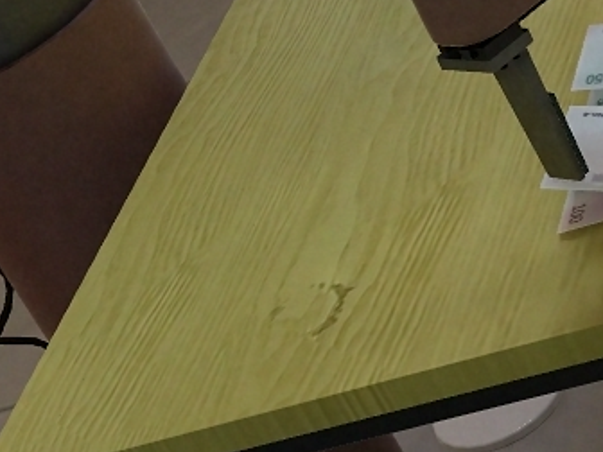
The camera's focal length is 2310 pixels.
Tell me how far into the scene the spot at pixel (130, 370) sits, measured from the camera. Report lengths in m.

1.22 m.

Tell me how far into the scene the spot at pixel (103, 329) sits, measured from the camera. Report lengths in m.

1.27 m.

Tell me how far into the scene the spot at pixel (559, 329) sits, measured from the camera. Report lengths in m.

1.05 m.

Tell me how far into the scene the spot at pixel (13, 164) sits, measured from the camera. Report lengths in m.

1.51 m.

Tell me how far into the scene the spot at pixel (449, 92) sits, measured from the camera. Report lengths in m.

1.31 m.

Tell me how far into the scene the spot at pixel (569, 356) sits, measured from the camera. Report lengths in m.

1.05 m.

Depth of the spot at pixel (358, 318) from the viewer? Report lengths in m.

1.15 m.

